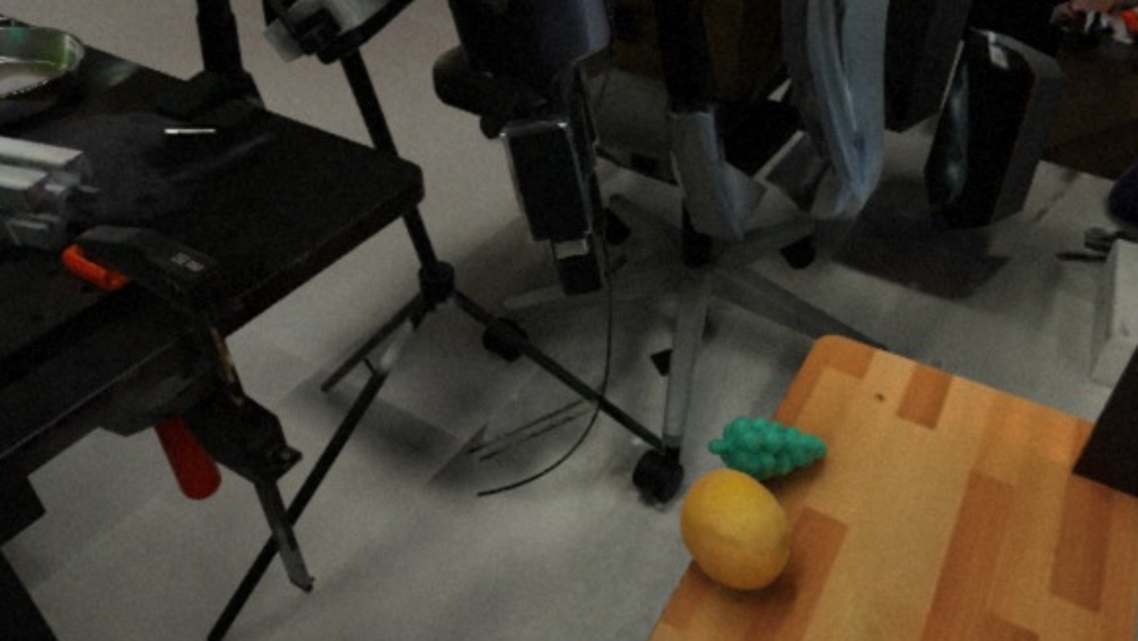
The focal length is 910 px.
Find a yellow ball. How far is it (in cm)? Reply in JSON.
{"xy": [727, 545], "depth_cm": 50.9}
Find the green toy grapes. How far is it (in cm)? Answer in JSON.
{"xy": [764, 447], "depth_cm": 58.7}
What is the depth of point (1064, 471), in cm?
62.8
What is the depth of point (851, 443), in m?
0.638
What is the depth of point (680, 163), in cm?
108.7
